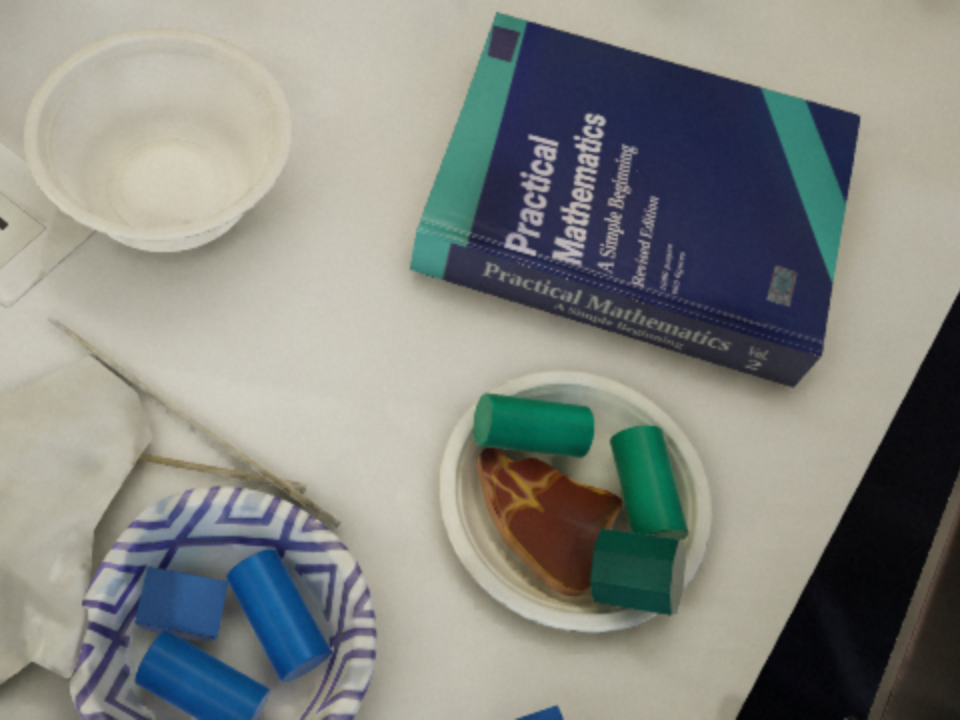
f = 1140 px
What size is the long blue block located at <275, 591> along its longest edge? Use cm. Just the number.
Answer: 6.5
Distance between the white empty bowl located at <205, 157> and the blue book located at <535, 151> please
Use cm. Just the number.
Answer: 20.7
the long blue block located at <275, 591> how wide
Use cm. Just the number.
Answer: 2.9
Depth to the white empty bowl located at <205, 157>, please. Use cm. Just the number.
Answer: 72.2
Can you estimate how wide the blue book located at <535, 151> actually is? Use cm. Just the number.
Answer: 23.6
